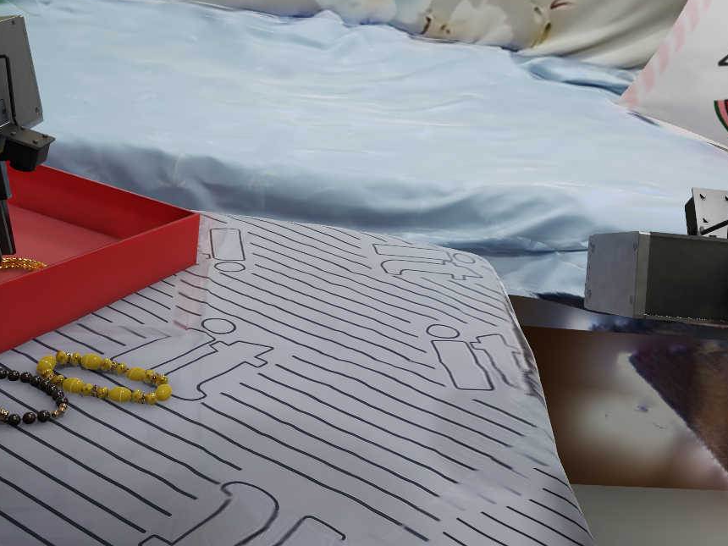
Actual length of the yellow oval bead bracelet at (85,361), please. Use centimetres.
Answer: 9.1 cm.
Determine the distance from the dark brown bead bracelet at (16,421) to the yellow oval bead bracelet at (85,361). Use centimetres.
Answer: Around 7.6 cm, point to point.
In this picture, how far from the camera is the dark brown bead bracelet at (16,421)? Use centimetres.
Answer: The camera is 57.9 cm from the dark brown bead bracelet at (16,421).
